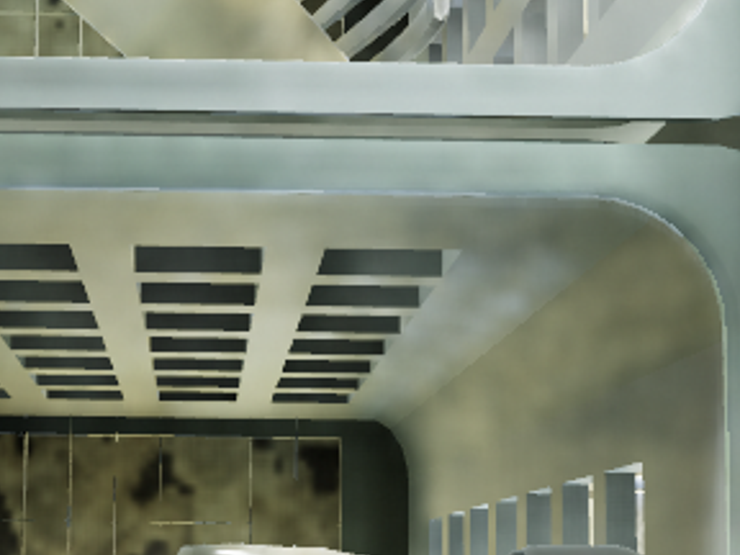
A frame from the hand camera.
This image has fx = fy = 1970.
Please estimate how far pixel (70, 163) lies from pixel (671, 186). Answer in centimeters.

3.3

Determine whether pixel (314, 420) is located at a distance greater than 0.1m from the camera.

yes

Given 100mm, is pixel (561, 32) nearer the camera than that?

no

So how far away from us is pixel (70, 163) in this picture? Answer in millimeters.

106

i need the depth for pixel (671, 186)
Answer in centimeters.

10.9

